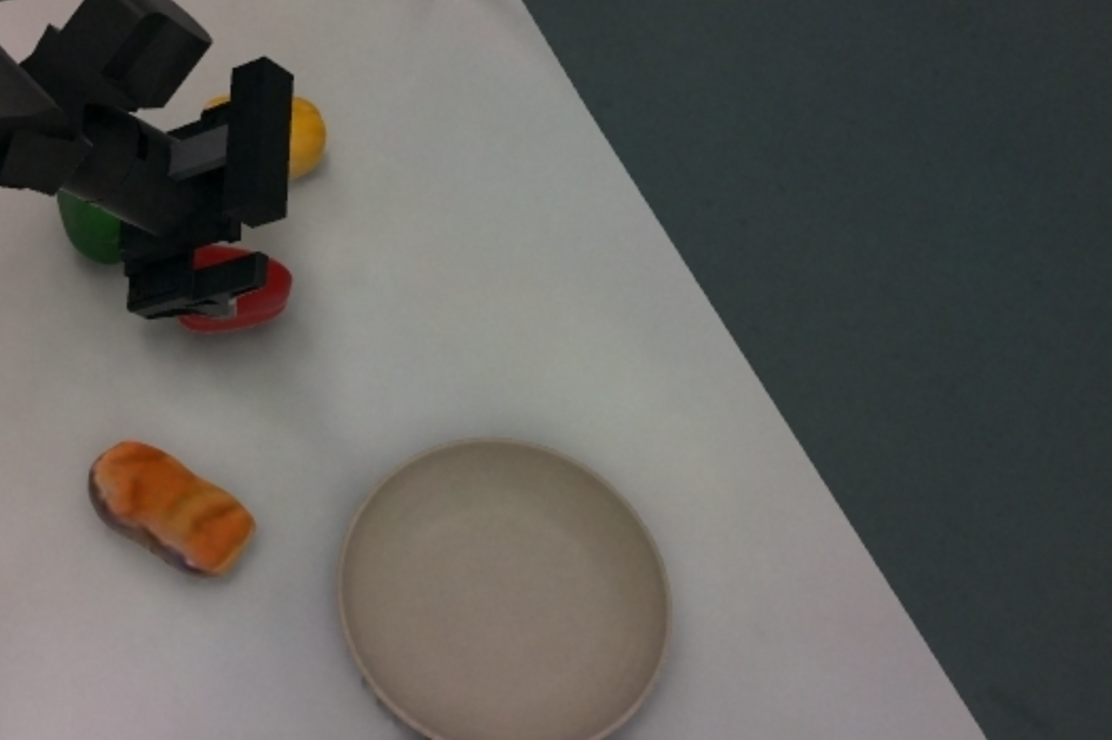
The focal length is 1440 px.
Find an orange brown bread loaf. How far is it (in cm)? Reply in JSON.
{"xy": [142, 493], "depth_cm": 91.6}
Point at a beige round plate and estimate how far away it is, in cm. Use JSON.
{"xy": [516, 601], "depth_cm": 95.7}
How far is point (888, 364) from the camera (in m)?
2.163
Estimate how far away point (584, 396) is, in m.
1.058
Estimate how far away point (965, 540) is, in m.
2.023
